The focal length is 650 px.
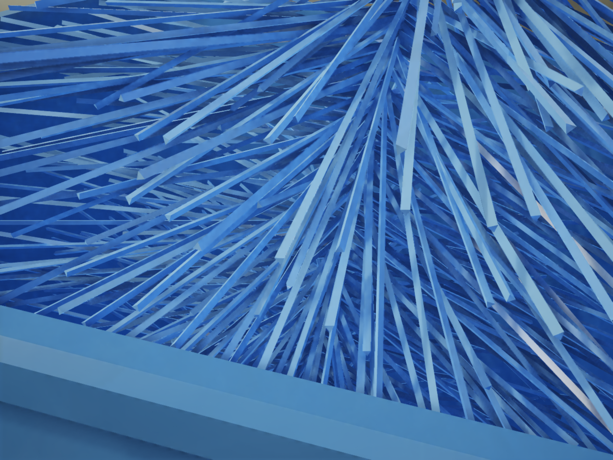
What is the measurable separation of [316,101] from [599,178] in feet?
0.079

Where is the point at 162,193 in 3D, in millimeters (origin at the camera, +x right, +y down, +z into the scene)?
(-16, -4, 70)

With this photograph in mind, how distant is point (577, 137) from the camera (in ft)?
0.150

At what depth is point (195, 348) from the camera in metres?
0.042

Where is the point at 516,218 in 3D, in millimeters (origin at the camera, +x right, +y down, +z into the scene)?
(18, -1, 56)

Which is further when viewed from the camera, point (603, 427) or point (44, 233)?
point (44, 233)

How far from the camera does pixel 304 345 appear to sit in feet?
0.153

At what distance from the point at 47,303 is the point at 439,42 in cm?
6.4

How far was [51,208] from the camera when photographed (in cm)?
8.6

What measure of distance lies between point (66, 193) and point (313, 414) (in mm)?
26

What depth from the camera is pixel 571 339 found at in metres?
0.053

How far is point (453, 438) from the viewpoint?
2.3 cm

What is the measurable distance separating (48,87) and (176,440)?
69mm

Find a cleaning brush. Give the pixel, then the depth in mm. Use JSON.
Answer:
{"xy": [331, 280], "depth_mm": 57}

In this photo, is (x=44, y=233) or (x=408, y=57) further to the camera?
(x=44, y=233)

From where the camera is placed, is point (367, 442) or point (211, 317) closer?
point (367, 442)

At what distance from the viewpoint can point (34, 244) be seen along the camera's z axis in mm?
60

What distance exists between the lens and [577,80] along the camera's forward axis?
3.0 centimetres
